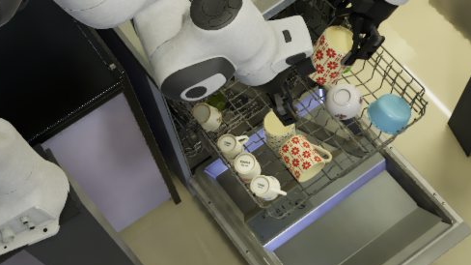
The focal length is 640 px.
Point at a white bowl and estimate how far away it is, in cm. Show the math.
Pixel: (345, 102)
Opposite edges: (331, 88), (356, 114)
Apparent size = sqrt((356 - 331)^2 + (114 - 88)^2) = 36 px
True size ≈ 9.3 cm
Distance = focal length * true size / apparent size = 640 * 9.3 / 36 = 165.3 cm
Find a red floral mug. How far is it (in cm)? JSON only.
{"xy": [303, 167], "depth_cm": 157.5}
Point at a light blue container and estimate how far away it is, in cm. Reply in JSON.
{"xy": [391, 109], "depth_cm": 160.1}
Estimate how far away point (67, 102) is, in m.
1.41
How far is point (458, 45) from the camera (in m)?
2.29
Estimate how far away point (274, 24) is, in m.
0.96
